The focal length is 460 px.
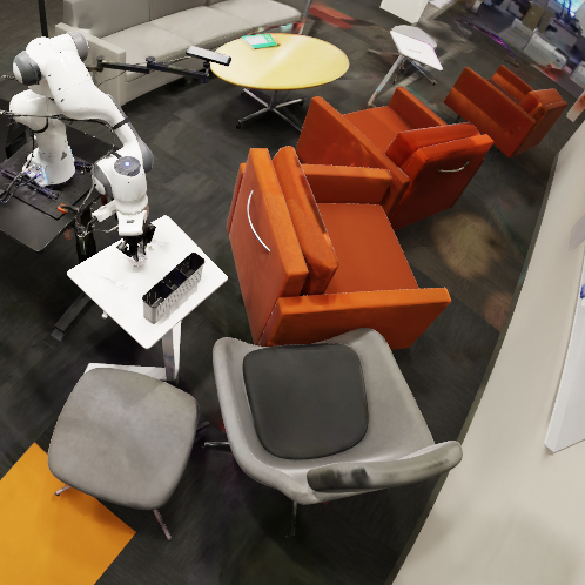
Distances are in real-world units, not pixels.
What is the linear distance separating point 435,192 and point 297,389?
1593 millimetres

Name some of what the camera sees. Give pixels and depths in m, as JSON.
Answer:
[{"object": "footstool", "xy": [115, 423], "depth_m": 1.504}, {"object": "grey lounge chair", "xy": [338, 415], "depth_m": 1.751}, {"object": "black cutlery rack", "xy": [163, 286], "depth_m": 1.462}]

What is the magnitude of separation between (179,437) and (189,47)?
1420 millimetres

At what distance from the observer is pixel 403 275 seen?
2.227 meters

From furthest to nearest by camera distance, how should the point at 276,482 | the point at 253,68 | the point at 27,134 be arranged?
the point at 253,68
the point at 27,134
the point at 276,482

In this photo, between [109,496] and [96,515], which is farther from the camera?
[96,515]

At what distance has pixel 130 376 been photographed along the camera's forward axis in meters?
1.634

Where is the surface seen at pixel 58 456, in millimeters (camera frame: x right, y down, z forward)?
(-814, 547, 1378)

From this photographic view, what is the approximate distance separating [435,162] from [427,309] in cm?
87.1

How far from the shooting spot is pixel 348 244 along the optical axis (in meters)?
2.238

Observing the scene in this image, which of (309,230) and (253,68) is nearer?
(309,230)

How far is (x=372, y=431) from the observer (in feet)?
5.691

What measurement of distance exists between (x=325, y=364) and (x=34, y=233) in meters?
1.229

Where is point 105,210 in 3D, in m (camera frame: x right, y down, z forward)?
(-0.515, -0.237, 1.199)

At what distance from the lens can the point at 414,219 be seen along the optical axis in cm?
283.8

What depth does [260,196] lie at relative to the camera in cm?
185.4

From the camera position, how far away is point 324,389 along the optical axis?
70.20 inches

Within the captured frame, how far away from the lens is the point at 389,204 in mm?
2490
